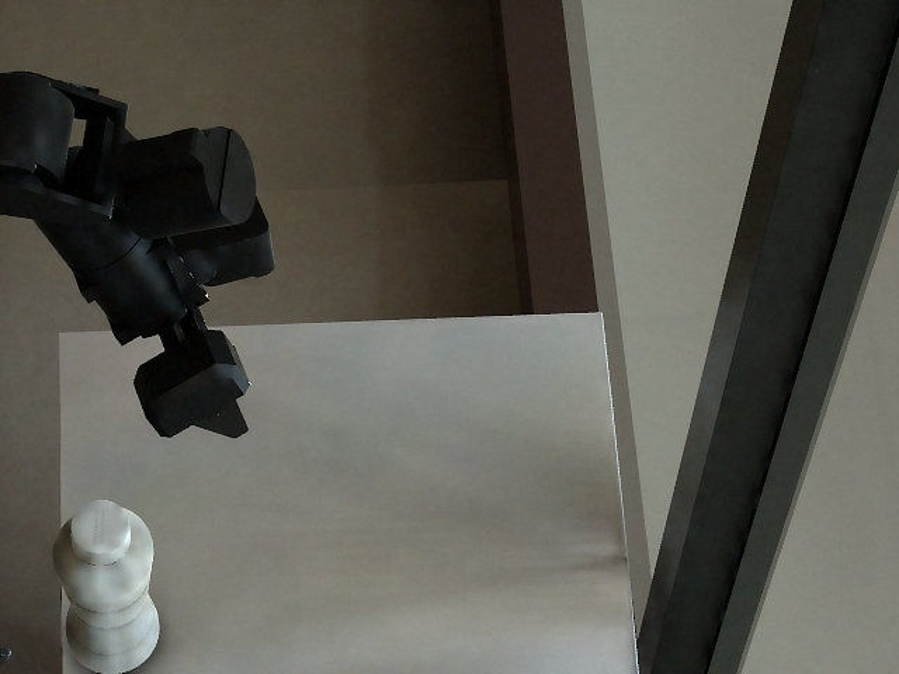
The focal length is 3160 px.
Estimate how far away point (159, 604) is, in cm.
221.2
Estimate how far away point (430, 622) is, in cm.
221.4
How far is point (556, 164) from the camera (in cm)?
313.0
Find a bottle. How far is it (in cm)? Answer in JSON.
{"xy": [121, 638], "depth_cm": 214.1}
